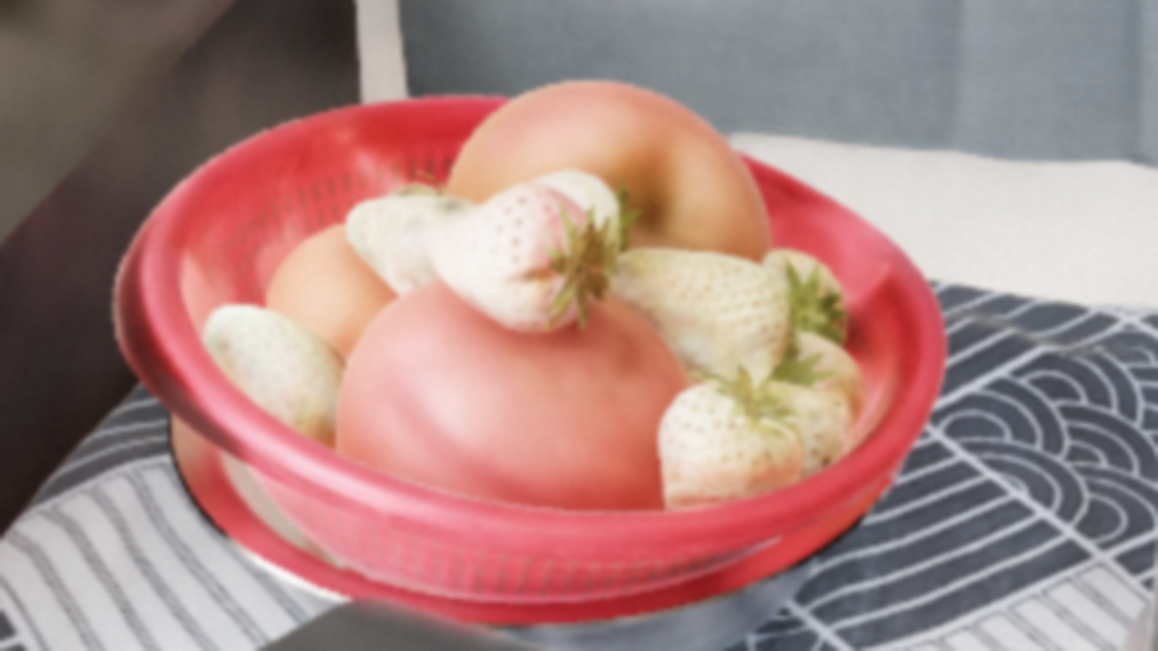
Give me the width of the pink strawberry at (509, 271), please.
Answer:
Around 3 centimeters.
